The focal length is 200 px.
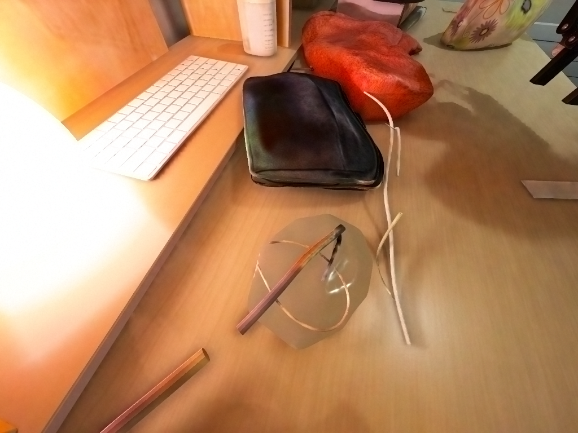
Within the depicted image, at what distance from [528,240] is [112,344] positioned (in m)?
0.396

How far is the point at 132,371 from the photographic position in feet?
0.482

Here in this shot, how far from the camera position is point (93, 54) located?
28.4 centimetres

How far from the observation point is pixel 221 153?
241 mm

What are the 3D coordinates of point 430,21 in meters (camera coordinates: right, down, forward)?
(0.409, -0.562, 0.574)

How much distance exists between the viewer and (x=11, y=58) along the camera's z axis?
0.218 metres

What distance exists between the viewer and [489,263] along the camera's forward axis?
196 millimetres

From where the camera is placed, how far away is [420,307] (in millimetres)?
174

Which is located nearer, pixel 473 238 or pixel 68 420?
pixel 68 420

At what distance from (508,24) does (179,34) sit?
2.336ft

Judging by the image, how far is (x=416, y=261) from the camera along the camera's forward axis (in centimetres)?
19.5

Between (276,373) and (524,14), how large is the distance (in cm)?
79.9

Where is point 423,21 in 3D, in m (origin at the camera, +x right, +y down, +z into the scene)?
(0.387, -0.561, 0.573)

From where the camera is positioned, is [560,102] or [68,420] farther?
[560,102]

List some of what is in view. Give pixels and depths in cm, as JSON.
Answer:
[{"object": "black pouch", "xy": [296, 112], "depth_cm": 23.6}, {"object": "white cable", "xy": [384, 237], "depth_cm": 18.9}, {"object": "whitish flat strip", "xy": [548, 192], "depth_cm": 24.2}, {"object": "white keyboard", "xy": [121, 149], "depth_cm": 23.4}]

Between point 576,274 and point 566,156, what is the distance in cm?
20.2

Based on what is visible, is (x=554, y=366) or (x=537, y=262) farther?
(x=537, y=262)

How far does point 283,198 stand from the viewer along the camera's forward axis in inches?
9.16
